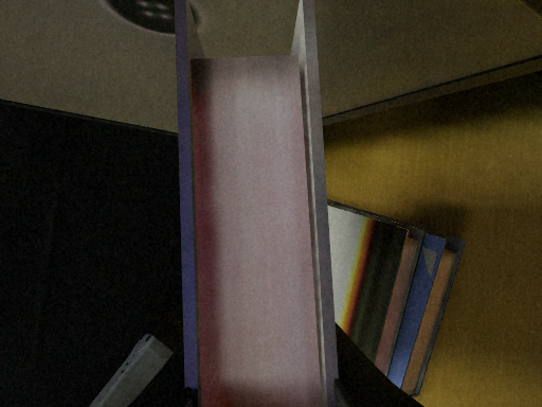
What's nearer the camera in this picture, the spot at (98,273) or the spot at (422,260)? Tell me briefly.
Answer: The spot at (422,260).
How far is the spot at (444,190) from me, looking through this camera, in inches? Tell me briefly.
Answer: That's 14.0 inches.
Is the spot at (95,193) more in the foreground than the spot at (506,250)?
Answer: No
